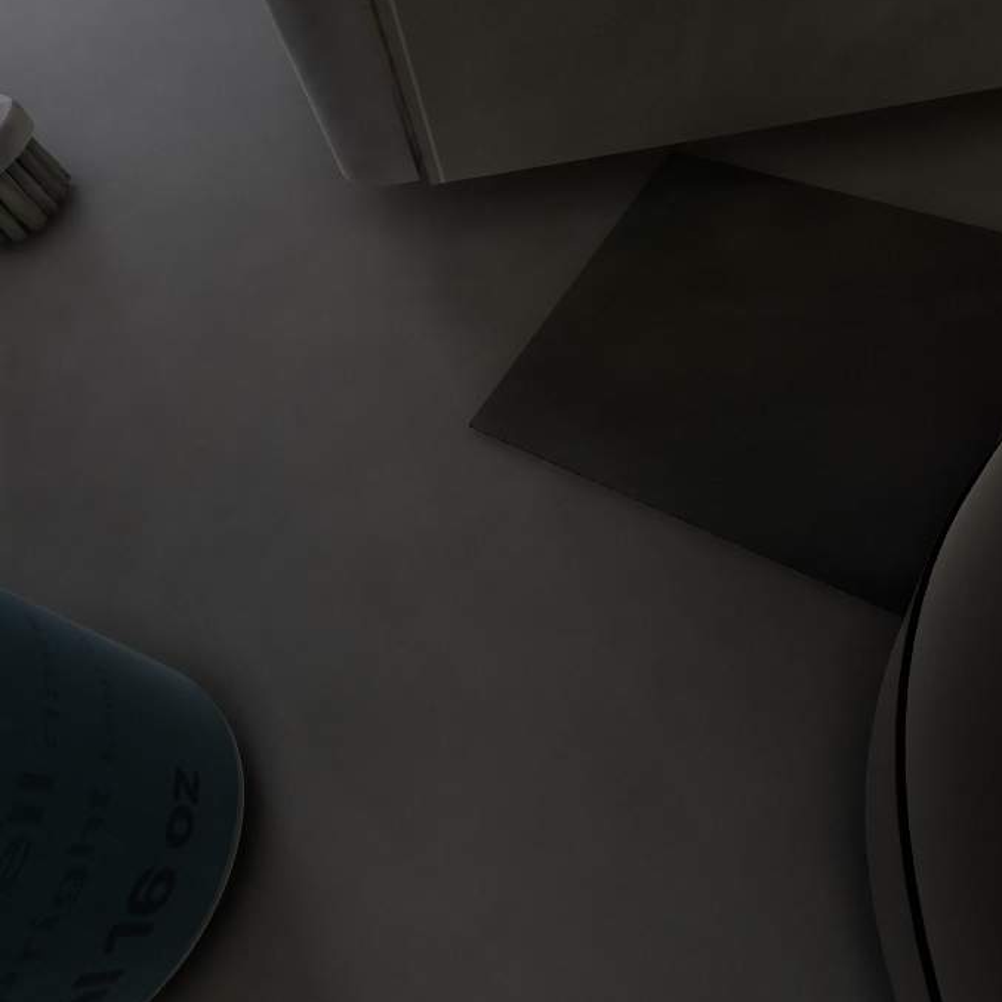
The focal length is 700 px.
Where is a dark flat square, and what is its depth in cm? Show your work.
Pixel: (888, 375)
Opposite edges: (589, 259), (997, 439)
Apparent size = √((997 - 589)² + (439 - 259)²) = 446 px
Real size ≈ 10.6 cm
Depth = focal length × real size / apparent size = 700 × 10.6 / 446 = 16.6 cm
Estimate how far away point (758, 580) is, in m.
0.139
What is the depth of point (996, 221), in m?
0.183
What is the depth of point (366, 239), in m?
0.205
